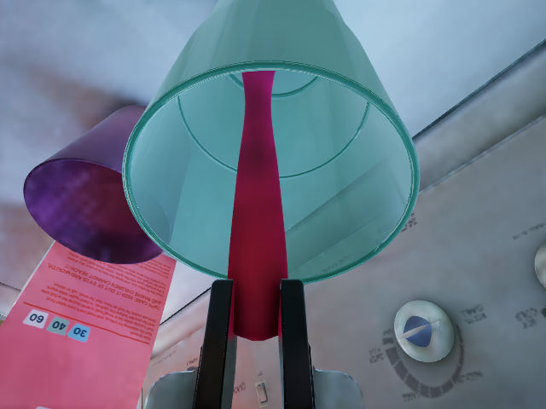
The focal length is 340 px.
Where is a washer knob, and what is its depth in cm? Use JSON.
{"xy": [432, 343], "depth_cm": 21.9}
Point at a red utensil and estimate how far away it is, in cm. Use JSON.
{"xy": [259, 295], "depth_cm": 10.8}
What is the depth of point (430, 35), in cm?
19.4
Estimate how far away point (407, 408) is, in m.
0.23
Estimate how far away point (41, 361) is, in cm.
22.4
